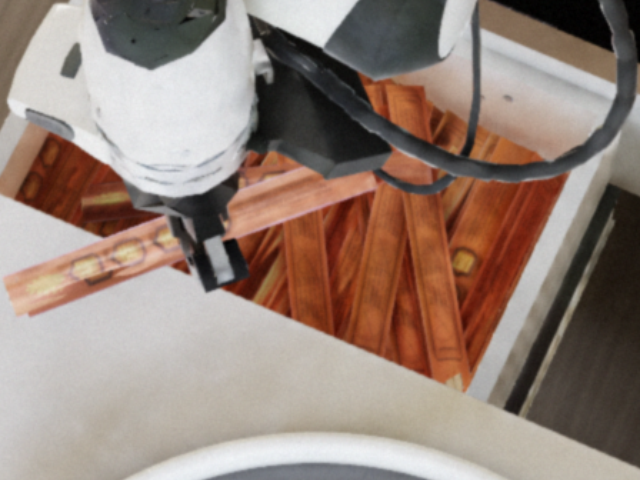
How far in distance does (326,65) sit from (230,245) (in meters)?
0.123

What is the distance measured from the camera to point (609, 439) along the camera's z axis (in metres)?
3.205

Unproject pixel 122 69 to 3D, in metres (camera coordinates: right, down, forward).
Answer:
(-0.098, -0.085, 1.942)

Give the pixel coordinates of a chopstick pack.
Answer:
(369, 306)

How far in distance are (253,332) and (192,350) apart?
0.038 metres

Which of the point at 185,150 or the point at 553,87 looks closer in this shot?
the point at 185,150

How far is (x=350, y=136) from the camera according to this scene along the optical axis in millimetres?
2092

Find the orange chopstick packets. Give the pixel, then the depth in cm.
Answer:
(72,266), 225.5 cm

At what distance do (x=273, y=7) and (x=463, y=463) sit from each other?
37.0 centimetres

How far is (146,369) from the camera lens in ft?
7.593

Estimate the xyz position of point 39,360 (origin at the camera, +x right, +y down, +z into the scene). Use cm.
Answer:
(-16.6, 7.1, 231.6)

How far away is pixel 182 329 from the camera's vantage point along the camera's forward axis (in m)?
2.323

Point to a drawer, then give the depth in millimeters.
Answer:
(569, 259), 2507 millimeters

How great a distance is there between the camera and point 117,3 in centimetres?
193.4

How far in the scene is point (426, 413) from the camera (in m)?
2.304

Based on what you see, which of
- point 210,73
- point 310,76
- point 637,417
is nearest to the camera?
point 210,73

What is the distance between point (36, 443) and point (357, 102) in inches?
13.84

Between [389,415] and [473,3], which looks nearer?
[473,3]

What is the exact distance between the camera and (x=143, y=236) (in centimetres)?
226.0

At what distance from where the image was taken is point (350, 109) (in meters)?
2.069
